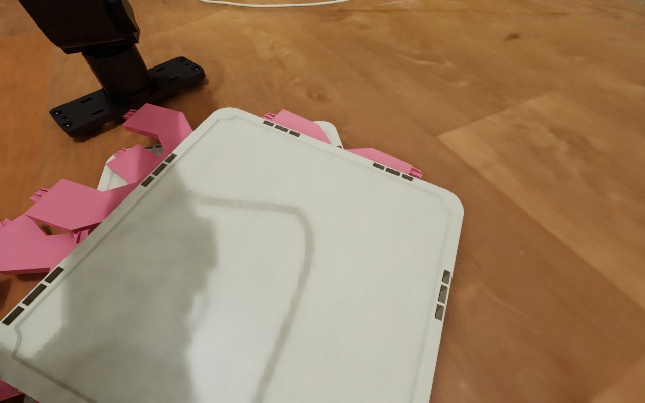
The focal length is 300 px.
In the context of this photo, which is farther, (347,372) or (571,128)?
(571,128)

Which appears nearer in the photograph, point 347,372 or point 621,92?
point 347,372

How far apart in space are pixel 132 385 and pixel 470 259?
0.885 feet

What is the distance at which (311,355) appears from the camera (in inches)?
7.89

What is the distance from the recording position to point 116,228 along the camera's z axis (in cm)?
23.4

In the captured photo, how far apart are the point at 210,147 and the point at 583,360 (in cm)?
34.8

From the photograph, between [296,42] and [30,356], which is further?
[296,42]

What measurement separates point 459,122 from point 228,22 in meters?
0.50

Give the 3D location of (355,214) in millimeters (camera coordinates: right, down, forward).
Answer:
(29, 11, 265)

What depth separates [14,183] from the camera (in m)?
0.34

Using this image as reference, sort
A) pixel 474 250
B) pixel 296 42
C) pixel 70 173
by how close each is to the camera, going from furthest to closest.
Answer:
pixel 296 42 → pixel 70 173 → pixel 474 250

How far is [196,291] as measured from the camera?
0.21 metres

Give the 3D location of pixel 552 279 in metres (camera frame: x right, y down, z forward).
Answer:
(0.197, 0.067, 0.259)

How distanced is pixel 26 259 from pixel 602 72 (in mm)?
754

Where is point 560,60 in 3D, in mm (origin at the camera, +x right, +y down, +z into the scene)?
(384, -227, 488)

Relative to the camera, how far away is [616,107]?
16.06 inches

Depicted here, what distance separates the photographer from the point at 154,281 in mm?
215

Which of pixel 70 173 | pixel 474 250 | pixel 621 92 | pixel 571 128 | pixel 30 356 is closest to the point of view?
pixel 30 356

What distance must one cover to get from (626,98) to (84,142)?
732 mm

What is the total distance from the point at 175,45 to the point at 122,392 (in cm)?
56.8

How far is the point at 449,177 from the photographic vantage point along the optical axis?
13.20 inches

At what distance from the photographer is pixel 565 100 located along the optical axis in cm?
42.1

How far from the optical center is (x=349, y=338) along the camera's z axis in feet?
0.69
